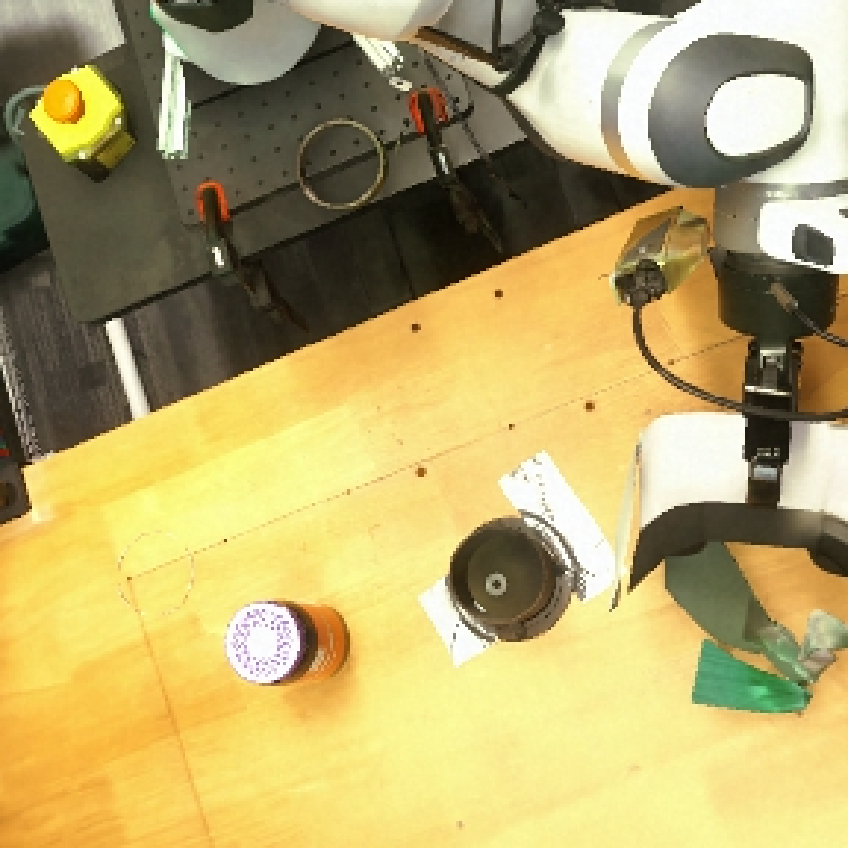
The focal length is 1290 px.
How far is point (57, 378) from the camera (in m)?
2.264
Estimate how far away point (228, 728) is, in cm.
116.0
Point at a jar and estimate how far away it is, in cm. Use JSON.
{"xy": [325, 661], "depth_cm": 107.1}
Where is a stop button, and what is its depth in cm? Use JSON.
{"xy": [75, 101], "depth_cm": 122.9}
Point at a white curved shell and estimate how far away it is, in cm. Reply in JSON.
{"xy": [696, 460], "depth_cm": 89.9}
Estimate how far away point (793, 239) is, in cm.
77.6
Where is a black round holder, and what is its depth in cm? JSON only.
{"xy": [552, 555], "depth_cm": 108.8}
